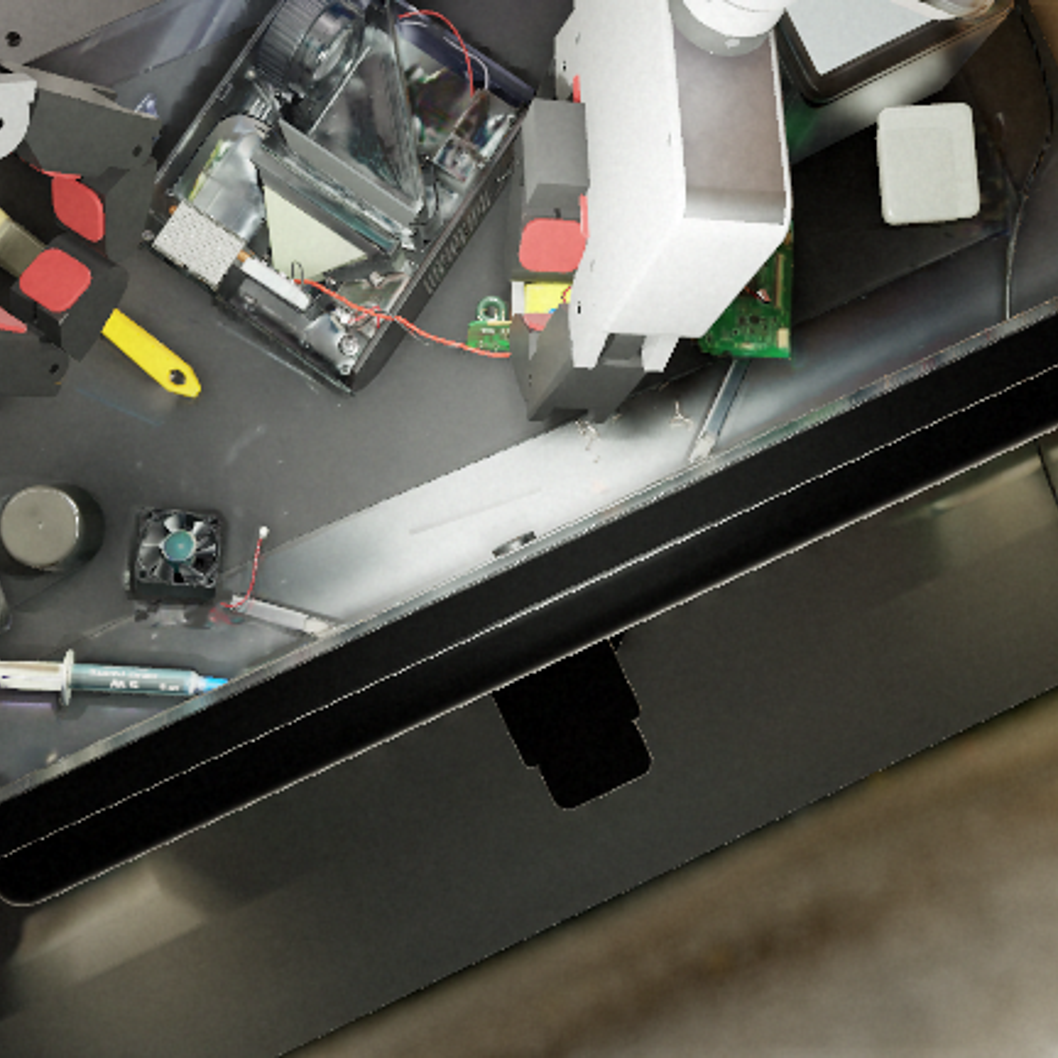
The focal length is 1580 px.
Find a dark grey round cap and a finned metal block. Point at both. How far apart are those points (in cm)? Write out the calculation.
Dark grey round cap: pixel (37, 515), depth ≈ 91.7 cm
Finned metal block: pixel (199, 243), depth ≈ 90.5 cm
Gap in the image plane ≈ 18.3 cm
Depth gap = 91.7 - 90.5 = 1.2 cm
Total distance = √(gap in the image plane² + depth gap²) = √(18.3² + 1.2²) = 18.3 cm
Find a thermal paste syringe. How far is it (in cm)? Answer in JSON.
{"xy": [11, 677], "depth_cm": 94.4}
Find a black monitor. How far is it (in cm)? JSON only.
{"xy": [660, 535], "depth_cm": 46.0}
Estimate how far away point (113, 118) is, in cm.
76.6
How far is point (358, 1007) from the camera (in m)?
0.971
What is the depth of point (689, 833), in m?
0.977
